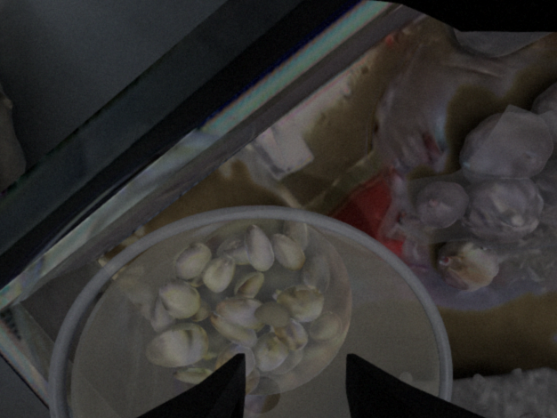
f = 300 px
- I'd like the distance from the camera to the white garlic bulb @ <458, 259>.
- The camera is 22.2cm from the white garlic bulb @ <458, 259>.
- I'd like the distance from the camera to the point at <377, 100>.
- The camera is 24.1cm from the point at <377, 100>.
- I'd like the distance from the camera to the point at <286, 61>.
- The camera is 14.3cm from the point at <286, 61>.
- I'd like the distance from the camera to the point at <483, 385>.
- The camera is 20.7cm from the point at <483, 385>.
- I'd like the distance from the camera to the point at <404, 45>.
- The camera is 23.8cm from the point at <404, 45>.
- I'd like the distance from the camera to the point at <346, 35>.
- The camera is 14.3cm from the point at <346, 35>.
